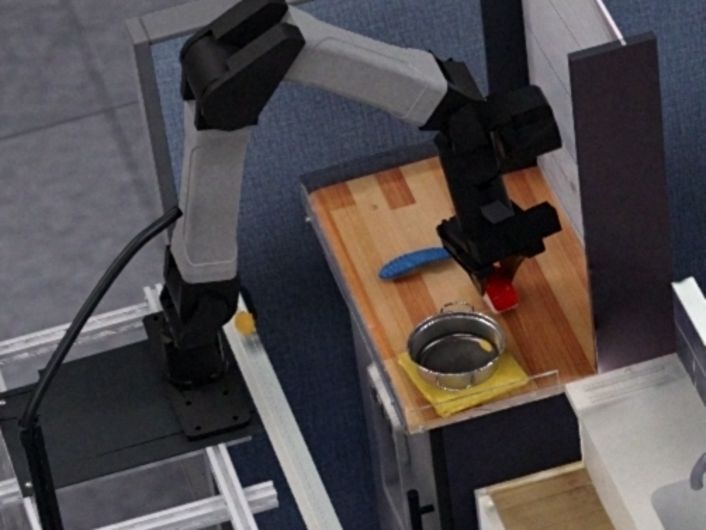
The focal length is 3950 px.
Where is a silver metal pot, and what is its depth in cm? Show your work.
Position in the image: (446, 364)
Opposite edges: (424, 380), (488, 316)
Size in pixels = √((488 - 424)² + (380 - 316)²) = 91 px
Real size ≈ 9.8 cm
Depth = focal length · real size / size in pixels = 3950 · 9.8 / 91 = 425.4 cm
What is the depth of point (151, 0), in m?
5.601
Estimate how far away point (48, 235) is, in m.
5.262
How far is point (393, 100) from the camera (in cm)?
392.0
